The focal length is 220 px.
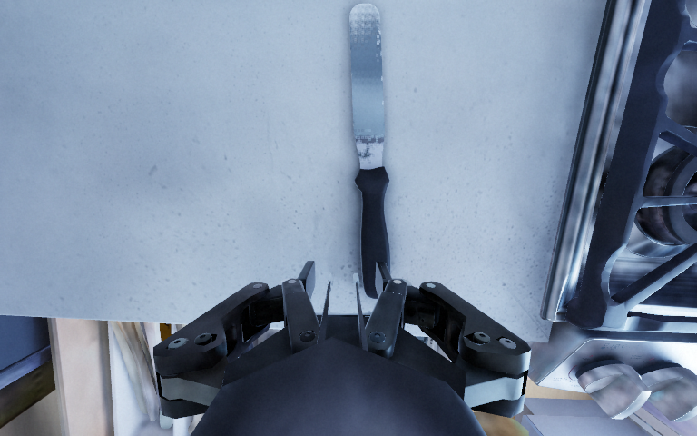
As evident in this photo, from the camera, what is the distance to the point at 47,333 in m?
0.339

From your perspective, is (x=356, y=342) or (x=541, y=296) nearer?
(x=356, y=342)

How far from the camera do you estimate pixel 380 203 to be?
0.215 metres

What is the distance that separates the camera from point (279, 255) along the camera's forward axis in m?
0.235

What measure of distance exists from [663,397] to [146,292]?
57.2cm

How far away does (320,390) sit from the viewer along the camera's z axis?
3.7 cm

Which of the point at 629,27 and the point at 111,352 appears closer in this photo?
the point at 629,27

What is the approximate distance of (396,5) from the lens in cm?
20.6

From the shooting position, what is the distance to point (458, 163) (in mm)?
229

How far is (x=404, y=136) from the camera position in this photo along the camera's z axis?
223 mm

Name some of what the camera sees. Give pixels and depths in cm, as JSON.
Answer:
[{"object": "black handled knife", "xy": [374, 123], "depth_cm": 21.4}, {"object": "range knob", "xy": [603, 383], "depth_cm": 23.6}]

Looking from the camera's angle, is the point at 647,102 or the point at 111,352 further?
the point at 111,352

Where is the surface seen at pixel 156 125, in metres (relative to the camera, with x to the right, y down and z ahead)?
(-0.184, -0.088, 0.213)

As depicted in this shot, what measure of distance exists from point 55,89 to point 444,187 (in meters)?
0.382

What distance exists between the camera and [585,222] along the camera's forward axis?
0.755 feet

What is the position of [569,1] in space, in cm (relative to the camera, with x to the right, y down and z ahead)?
(21.0, -20.6, 21.1)

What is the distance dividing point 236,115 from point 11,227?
25.2 cm

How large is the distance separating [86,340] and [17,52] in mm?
388
